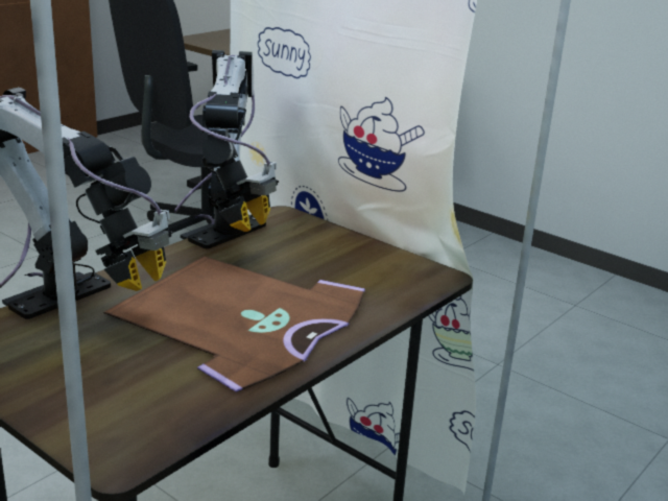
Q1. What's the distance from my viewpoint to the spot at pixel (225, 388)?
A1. approx. 1.49 metres

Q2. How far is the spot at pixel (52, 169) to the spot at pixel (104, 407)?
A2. approx. 0.63 metres

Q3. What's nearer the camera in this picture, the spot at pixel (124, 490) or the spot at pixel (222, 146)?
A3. the spot at pixel (124, 490)

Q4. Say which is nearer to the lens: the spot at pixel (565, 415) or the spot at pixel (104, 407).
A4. the spot at pixel (104, 407)

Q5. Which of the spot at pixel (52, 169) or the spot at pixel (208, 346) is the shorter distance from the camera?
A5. the spot at pixel (52, 169)

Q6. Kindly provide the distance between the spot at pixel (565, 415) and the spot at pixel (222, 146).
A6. approx. 1.56 metres

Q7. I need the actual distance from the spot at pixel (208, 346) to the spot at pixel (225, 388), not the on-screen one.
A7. approx. 0.14 metres

